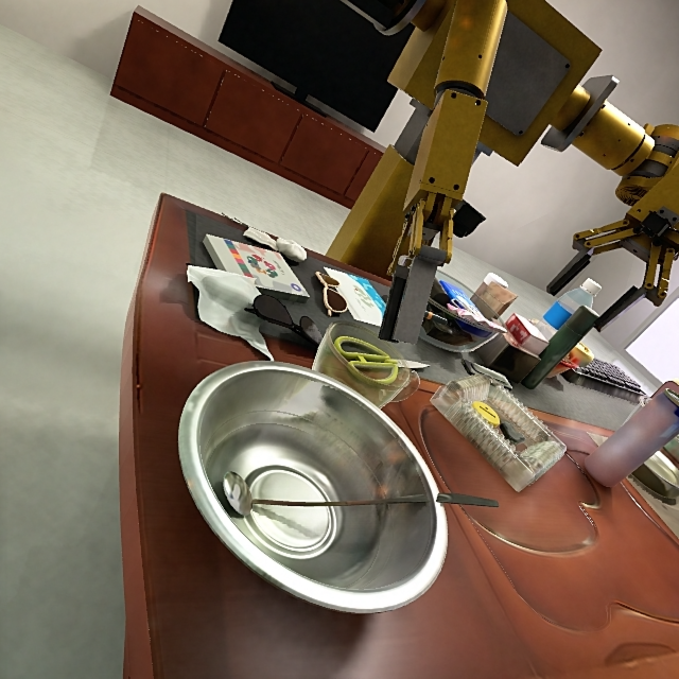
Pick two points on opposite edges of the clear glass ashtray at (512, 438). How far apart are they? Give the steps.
True size ~ 16.9 cm
Opposite edges: (455, 379), (545, 472)
Apparent size = sqrt((545 - 455)**2 + (472 - 379)**2) = 129 px
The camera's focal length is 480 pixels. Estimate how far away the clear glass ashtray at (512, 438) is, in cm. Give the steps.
Depth = focal length * true size / apparent size = 480 * 16.9 / 129 = 62.9 cm
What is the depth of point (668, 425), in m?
0.698
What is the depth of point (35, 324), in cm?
116.3
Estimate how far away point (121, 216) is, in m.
1.794
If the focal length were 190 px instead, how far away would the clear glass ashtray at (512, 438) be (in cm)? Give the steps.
Depth = focal length * true size / apparent size = 190 * 16.9 / 129 = 24.9 cm
